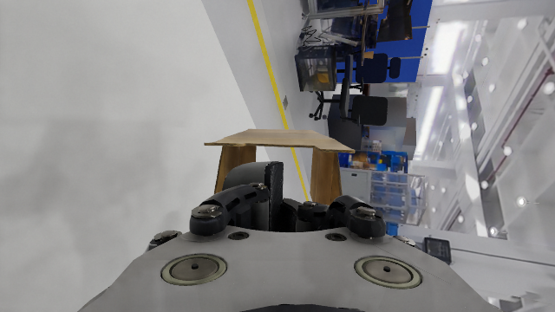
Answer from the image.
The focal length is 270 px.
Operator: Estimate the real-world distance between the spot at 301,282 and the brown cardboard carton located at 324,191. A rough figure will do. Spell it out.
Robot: seven inches
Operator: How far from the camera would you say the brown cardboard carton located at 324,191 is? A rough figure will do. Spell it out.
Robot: nine inches
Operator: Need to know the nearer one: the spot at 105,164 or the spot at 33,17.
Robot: the spot at 33,17
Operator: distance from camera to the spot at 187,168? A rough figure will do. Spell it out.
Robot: seventeen inches
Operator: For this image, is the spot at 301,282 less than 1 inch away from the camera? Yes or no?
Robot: no
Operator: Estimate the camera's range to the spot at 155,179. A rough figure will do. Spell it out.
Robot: fourteen inches
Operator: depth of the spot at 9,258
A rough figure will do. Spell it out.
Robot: nine inches
